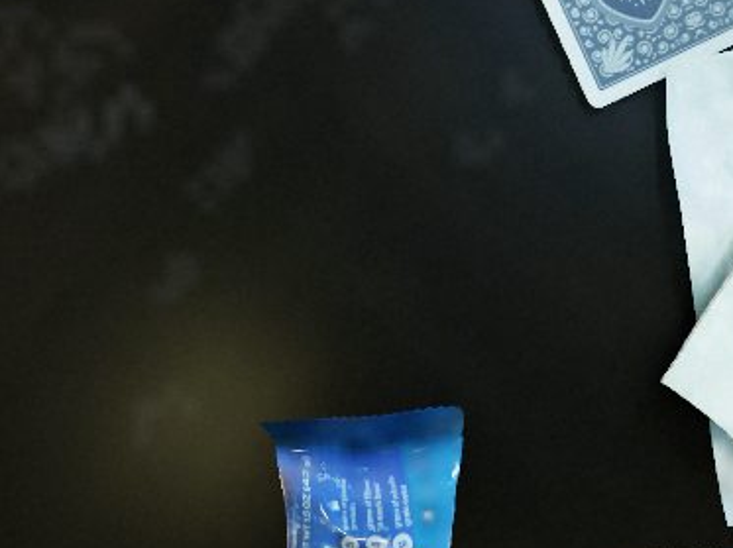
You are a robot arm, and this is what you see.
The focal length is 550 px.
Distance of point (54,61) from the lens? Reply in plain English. The photo places point (54,61) at a depth of 183 millimetres.
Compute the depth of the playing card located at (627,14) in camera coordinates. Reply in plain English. Along the camera's viewing axis, the playing card located at (627,14) is 189 millimetres out.
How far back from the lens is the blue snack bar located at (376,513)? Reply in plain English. The depth of the blue snack bar located at (376,513) is 130 millimetres.
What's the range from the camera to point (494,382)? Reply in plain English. The camera depth at point (494,382) is 181 millimetres.
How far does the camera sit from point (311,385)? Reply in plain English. Looking through the camera, point (311,385) is about 179 millimetres away.
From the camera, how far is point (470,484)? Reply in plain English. From where the picture was taken, point (470,484) is about 179 millimetres away.
